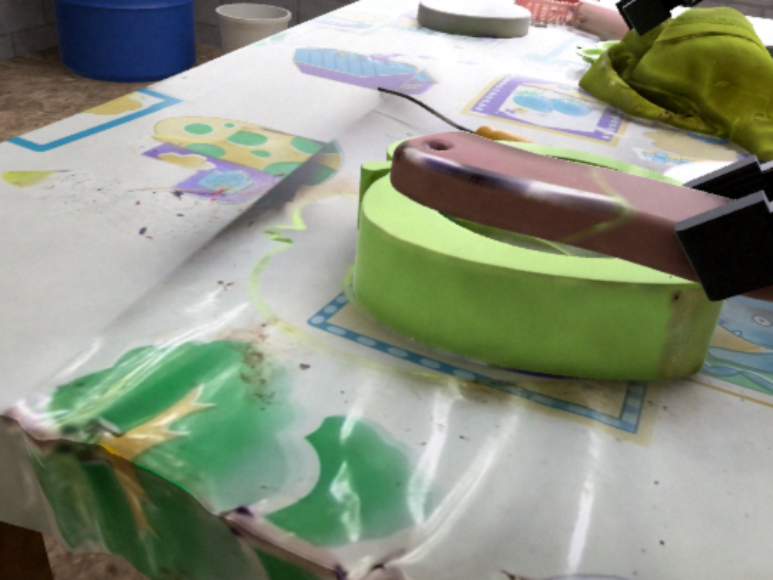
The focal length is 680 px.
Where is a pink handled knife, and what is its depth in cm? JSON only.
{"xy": [540, 189], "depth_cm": 16.4}
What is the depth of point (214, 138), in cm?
45.2
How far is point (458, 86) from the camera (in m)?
0.577
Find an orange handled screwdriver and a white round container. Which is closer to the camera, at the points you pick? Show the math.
Orange handled screwdriver: pixel (500, 135), depth ≈ 43.7 cm
White round container: pixel (500, 25), depth ≈ 73.2 cm
Comparison: 43.7 < 73.2
Answer: orange handled screwdriver
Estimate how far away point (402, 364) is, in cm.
26.0
